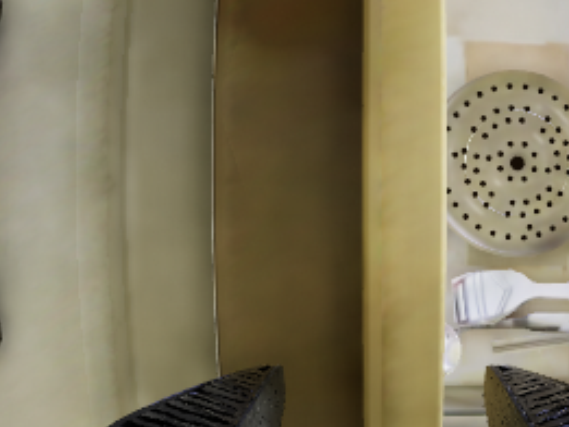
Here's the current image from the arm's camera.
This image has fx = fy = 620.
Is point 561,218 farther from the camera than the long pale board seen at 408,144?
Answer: Yes.
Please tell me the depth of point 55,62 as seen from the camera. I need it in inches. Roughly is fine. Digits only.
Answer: 9
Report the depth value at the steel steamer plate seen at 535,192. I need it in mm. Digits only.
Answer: 719
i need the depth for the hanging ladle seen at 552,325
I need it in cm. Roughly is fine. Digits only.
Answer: 72
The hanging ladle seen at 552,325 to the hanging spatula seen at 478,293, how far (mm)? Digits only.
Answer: 109
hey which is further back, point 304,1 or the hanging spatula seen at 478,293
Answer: hanging spatula seen at 478,293
